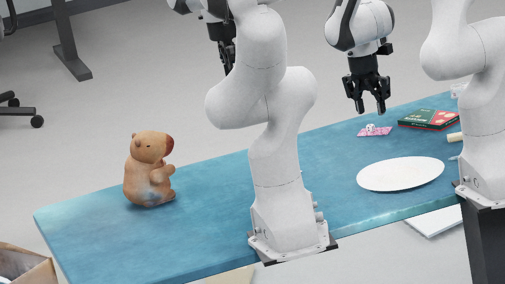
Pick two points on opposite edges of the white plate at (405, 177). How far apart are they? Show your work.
Real size ≈ 21.3 cm
Opposite edges: (356, 179), (444, 167)
Size in pixels = √((444 - 356)² + (179 - 167)²) = 89 px
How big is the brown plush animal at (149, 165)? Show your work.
Real size ≈ 19.1 cm
Opposite edges: (149, 130), (149, 206)
Size in pixels = 206 - 130 = 76 px
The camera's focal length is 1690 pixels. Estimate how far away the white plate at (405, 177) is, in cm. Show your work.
Depth = focal length × real size / size in pixels = 1690 × 21.3 / 89 = 404.5 cm
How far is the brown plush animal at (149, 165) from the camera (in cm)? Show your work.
Depth = focal length × real size / size in pixels = 1690 × 19.1 / 76 = 424.7 cm
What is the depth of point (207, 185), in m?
4.297
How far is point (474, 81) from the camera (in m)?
3.878
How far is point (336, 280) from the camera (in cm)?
535.1
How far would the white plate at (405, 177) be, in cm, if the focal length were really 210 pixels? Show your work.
Depth = focal length × real size / size in pixels = 210 × 21.3 / 89 = 50.3 cm
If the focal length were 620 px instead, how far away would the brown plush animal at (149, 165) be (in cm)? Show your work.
Depth = focal length × real size / size in pixels = 620 × 19.1 / 76 = 155.8 cm
